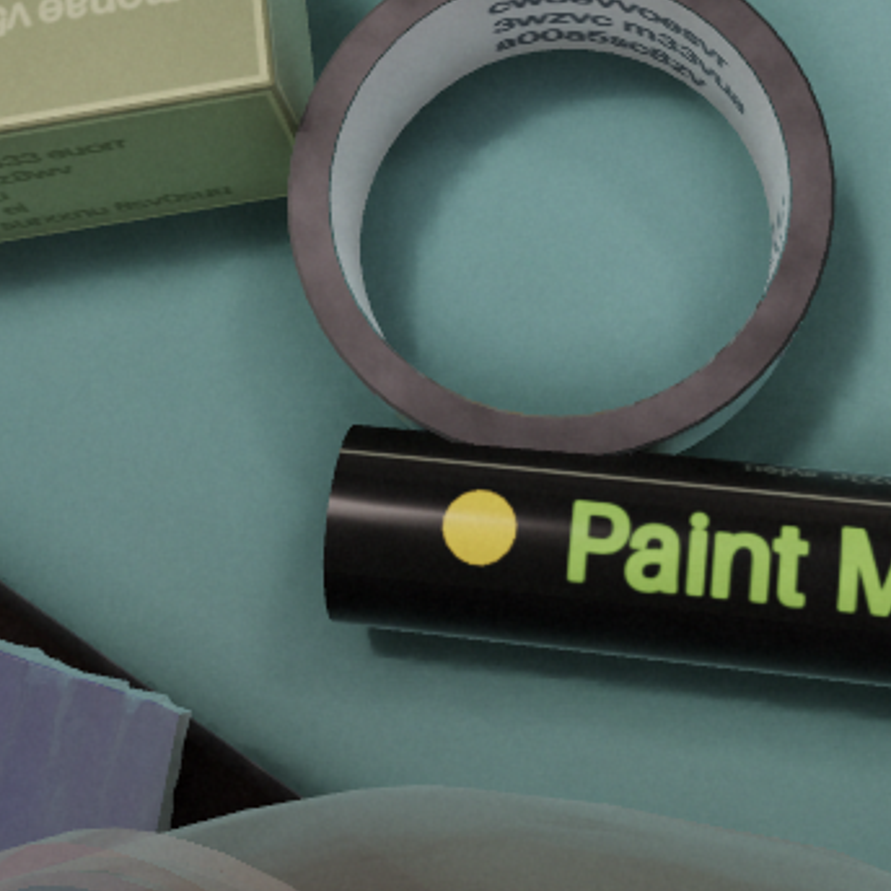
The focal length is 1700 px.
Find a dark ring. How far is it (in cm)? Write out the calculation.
Location: (464, 32)
Endpoints: (290, 169), (833, 215)
Span in pixels = √((833 − 290)² + (215 − 169)²) = 545 px
True span ≈ 3.9 cm
Depth = focal length × true span ÷ span in pixels = 1700 × 3.9 ÷ 545 = 12.2 cm
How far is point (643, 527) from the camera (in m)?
0.111
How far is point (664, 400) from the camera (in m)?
0.117
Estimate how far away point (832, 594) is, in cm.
10.9
